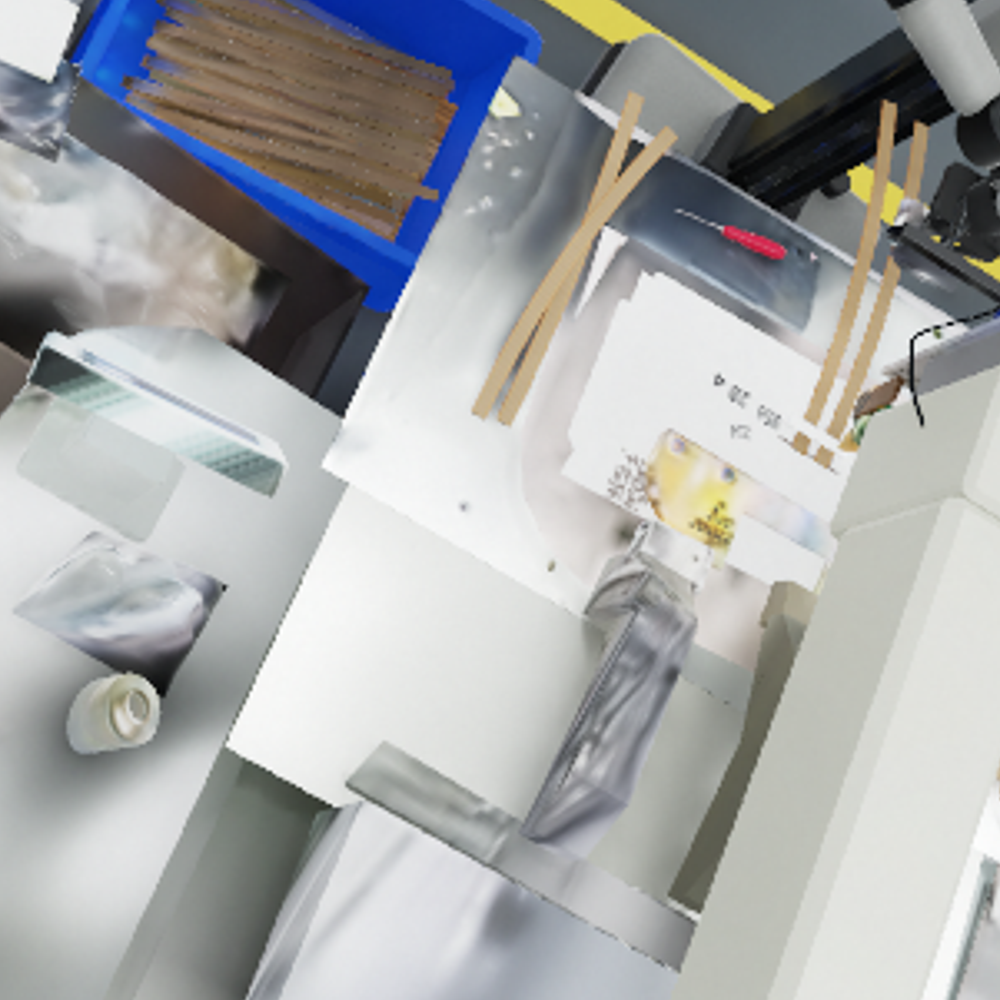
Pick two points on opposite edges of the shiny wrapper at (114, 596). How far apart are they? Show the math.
Real size: about 15.5 cm
Endpoints: (56, 563), (195, 641)
Size in the image = sqrt((195 - 56)^2 + (641 - 563)^2) = 159 px
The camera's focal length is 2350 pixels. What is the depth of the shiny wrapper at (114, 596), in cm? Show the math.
Depth = focal length * real size / size in the image = 2350 * 15.5 / 159 = 229.1 cm
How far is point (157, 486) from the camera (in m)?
2.222
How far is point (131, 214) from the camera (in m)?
2.988
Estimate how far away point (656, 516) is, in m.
2.363
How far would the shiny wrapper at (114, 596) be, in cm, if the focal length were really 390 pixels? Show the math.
Depth = focal length * real size / size in the image = 390 * 15.5 / 159 = 38.0 cm
